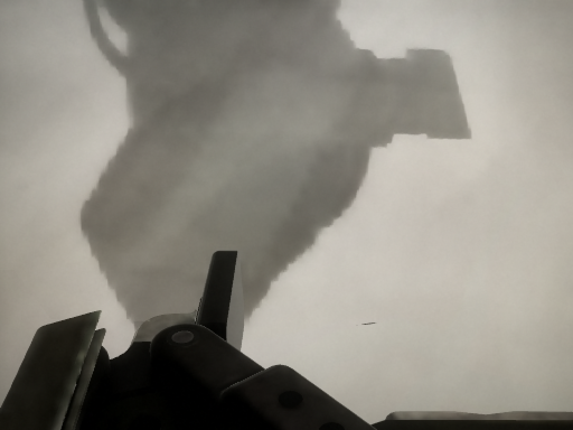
Which of the surface at [178, 167] and the surface at [50, 41] has the smaller distance to the fingertips?
It's the surface at [178, 167] that's closer.

I need to point straight at the surface at [293, 97]. How much left/right, how much up/down?
Move 3.2 centimeters left and 0.0 centimeters up to align with the surface at [293, 97].

please estimate depth for the surface at [293, 97]
It's 36.3 centimeters away.

